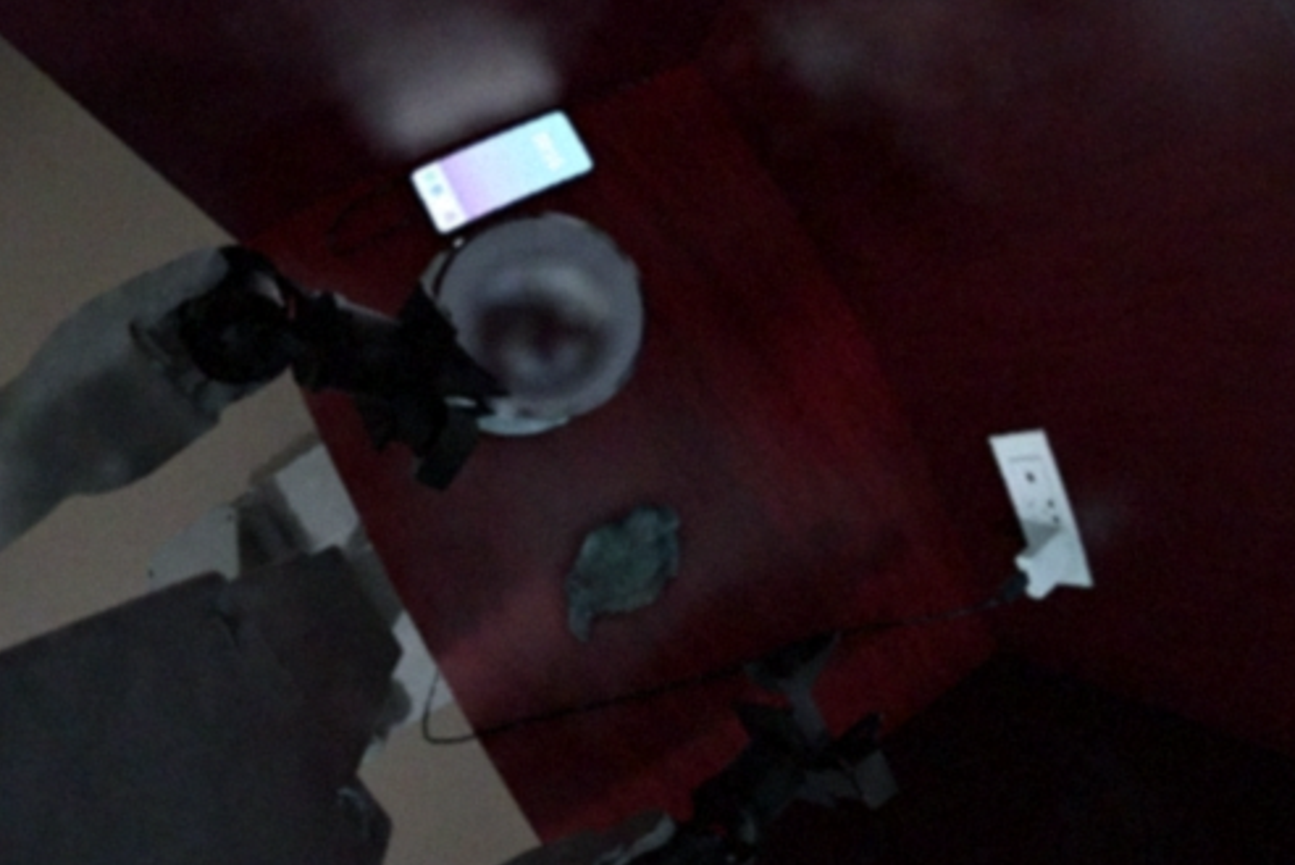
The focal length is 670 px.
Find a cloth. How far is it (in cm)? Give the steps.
Pixel: (618, 582)
Endpoints: (567, 601), (674, 535)
Apparent span = √((674 - 567)² + (601 - 535)²) = 126 px
True span ≈ 11.8 cm
Depth = focal length × true span / apparent span = 670 × 11.8 / 126 = 62.7 cm
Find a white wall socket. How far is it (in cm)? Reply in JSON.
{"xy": [1049, 500], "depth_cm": 48.9}
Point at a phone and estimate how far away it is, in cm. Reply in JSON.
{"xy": [552, 156], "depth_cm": 59.7}
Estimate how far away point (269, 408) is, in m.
1.310
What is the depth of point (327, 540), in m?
1.089
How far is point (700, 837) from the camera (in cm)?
40.2
